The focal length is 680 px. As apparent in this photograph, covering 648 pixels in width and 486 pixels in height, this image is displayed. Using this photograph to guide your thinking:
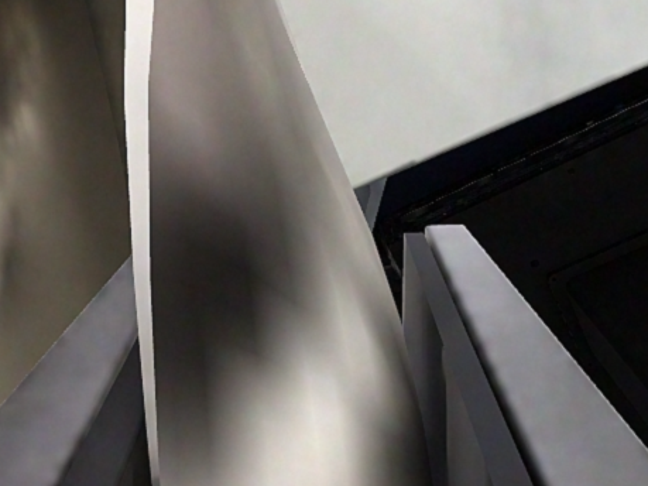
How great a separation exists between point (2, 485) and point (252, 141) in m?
0.023

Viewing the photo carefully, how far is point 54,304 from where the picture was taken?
31.1 centimetres

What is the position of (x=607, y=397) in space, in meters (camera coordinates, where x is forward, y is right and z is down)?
(1.071, 0.447, 0.243)

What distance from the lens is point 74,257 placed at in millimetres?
326

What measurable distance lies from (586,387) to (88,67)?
0.339m

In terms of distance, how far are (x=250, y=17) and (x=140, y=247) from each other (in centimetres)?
1.5

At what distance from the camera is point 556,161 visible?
0.956 metres

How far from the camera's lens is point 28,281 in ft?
0.935

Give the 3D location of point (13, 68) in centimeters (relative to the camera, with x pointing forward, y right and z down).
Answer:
(26.1, -12.0, -6.8)

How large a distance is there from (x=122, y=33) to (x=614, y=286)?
2.513 ft

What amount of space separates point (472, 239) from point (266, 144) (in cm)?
3.4

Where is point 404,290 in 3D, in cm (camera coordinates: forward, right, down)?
(7.1, 0.8, 0.5)

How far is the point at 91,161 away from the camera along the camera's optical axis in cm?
34.0

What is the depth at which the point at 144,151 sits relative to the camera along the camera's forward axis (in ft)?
0.115

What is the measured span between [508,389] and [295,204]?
18 millimetres

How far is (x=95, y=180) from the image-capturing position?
34.6cm

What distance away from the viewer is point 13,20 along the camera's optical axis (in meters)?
0.259

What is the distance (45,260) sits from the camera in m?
0.299
